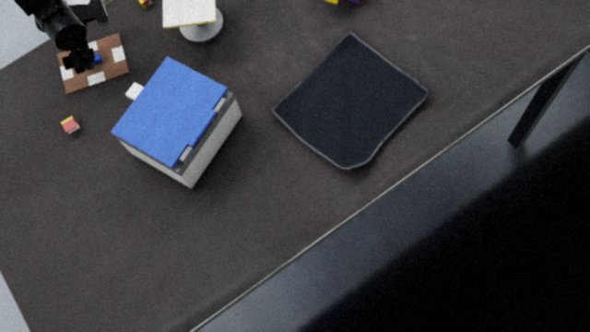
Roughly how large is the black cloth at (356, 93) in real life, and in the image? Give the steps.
Actual span ≈ 24.5 cm
Endpoints: (308, 147), (387, 60)
Span in the image = √((387 − 308)² + (147 − 60)²) = 118 px
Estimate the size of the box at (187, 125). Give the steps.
Actual span ≈ 20.2 cm
Endpoints: (127, 90), (221, 145)
Span in the image = √((221 − 127)² + (145 − 90)²) = 109 px
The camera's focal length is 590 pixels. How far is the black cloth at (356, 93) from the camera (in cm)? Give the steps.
Distance = focal length × actual span ÷ span in the image = 590 × 24.5 ÷ 118 = 122.5 cm
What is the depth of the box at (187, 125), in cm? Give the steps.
Distance = focal length × actual span ÷ span in the image = 590 × 20.2 ÷ 109 = 109.3 cm
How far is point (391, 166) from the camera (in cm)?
111.6
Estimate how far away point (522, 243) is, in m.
1.781
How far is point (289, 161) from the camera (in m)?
1.139
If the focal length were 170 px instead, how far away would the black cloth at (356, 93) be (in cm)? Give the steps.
Distance = focal length × actual span ÷ span in the image = 170 × 24.5 ÷ 118 = 35.3 cm
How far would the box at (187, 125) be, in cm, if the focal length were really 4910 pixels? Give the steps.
Distance = focal length × actual span ÷ span in the image = 4910 × 20.2 ÷ 109 = 909.9 cm
